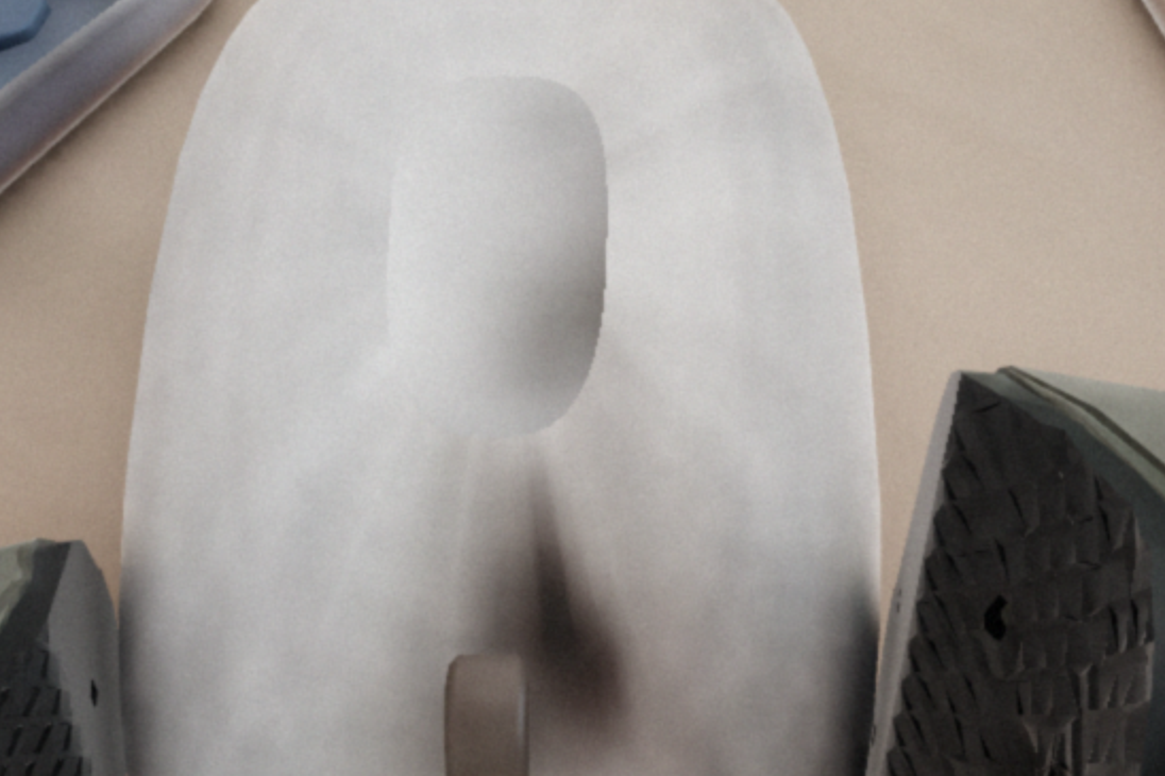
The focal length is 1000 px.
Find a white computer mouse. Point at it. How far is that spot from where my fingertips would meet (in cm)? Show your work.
Where the fingertips would meet: at (503, 581), depth: about 8.4 cm
White computer mouse: at (430, 764), depth: about 7.0 cm
Forward = object depth - fingertip depth = 7.0 - 8.4 = -1.4 cm
Right of the fingertips: about -0.4 cm
Down from the fingertips: about 1.1 cm
Distance = sqrt(forward^2 + right^2 + down^2) = sqrt((-1.4)^2 + (-0.4)^2 + 1.1^2) = 1.8 cm
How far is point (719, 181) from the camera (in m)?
0.081
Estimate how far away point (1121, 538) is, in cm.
4.1
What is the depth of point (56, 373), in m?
0.134
